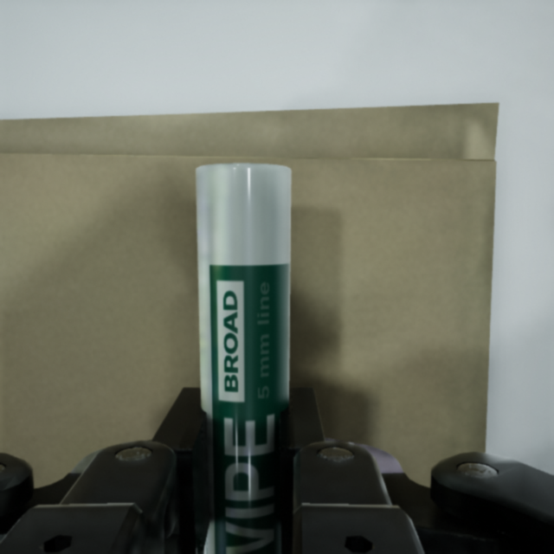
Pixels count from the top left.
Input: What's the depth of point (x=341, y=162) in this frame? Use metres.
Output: 0.15 m
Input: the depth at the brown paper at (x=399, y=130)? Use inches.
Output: 6 in
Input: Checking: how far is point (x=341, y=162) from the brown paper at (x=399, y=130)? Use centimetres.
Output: 2 cm
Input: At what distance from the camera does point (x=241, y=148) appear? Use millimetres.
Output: 156 mm
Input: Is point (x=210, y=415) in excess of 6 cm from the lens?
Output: Yes
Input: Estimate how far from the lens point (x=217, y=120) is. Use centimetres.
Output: 16 cm
